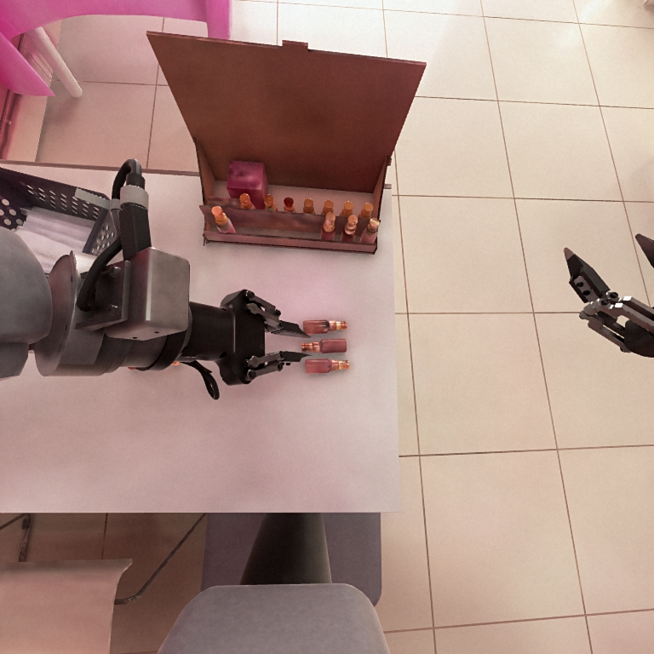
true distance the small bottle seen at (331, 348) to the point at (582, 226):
160.5 cm.
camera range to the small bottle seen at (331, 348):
39.7 cm.
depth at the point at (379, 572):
81.8 cm.
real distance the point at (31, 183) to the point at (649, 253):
71.5 cm.
